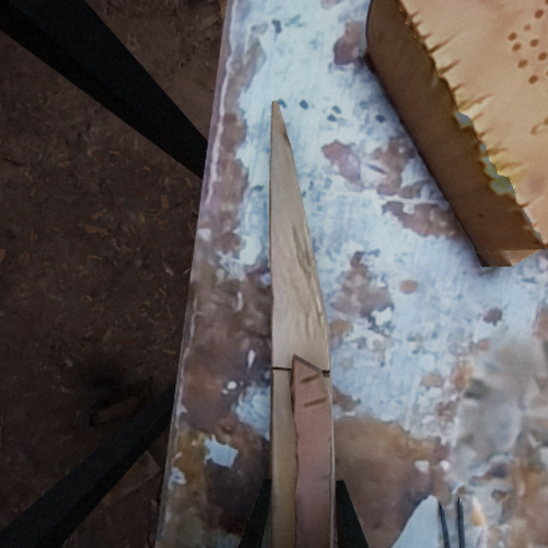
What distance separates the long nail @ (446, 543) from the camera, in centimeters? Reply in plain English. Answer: Measured from the camera, the long nail @ (446, 543) is 12.5 cm away.
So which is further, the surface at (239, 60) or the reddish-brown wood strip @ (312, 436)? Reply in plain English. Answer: From the camera's viewpoint, the farther of the surface at (239, 60) and the reddish-brown wood strip @ (312, 436) is the surface at (239, 60).
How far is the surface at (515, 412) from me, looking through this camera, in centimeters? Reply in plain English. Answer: Along the camera's viewing axis, the surface at (515, 412) is 12.1 cm out.
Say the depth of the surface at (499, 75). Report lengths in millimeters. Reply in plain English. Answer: From the lens, the surface at (499, 75) is about 82 mm away.
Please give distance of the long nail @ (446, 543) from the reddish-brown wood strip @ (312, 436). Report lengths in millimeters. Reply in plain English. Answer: The Euclidean distance from the long nail @ (446, 543) to the reddish-brown wood strip @ (312, 436) measures 95 mm.
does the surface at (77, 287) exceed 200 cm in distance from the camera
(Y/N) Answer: N.
